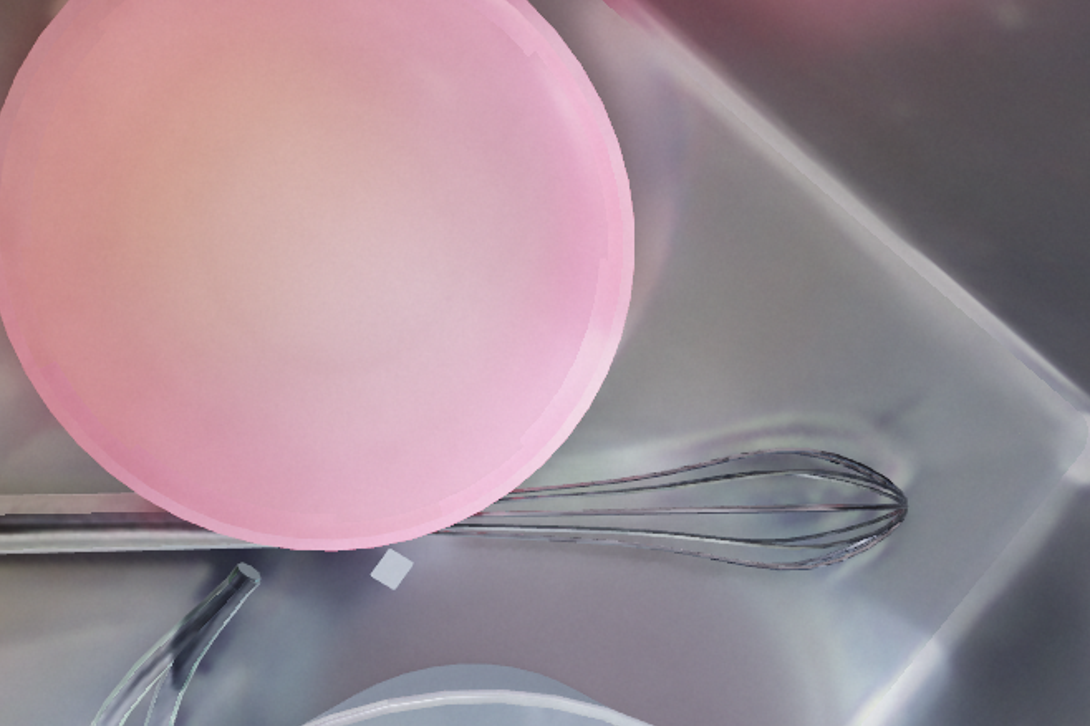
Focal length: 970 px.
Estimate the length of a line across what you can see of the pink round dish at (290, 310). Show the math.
Real size ~ 19.7 cm
Edges: (86, 451), (531, 5)
Apparent size = sqrt((531 - 86)**2 + (451 - 5)**2) = 630 px
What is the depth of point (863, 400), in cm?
38.7
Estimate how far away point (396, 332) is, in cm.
34.5
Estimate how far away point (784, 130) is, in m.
0.337
